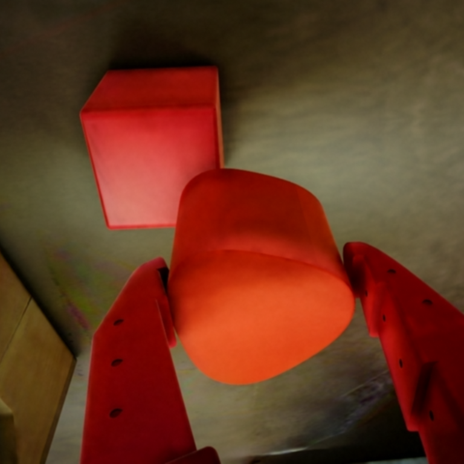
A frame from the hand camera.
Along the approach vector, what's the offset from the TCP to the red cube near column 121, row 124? about 3.4 cm
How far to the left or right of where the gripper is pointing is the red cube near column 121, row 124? 3.7 cm left
